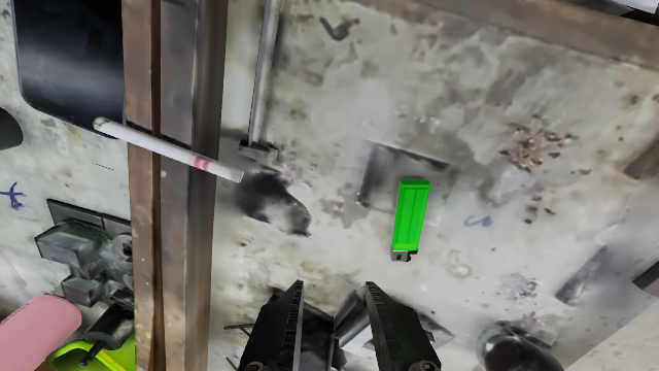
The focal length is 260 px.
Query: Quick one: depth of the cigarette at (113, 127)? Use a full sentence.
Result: From the lens, the cigarette at (113, 127) is about 0.146 m away.
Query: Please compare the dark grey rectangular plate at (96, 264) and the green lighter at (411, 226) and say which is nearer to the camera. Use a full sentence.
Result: Of the green lighter at (411, 226) and the dark grey rectangular plate at (96, 264), the one nearer the lens is the green lighter.
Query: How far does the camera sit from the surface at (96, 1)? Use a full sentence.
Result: From the viewpoint of this photo, the surface at (96, 1) is 0.151 m away.
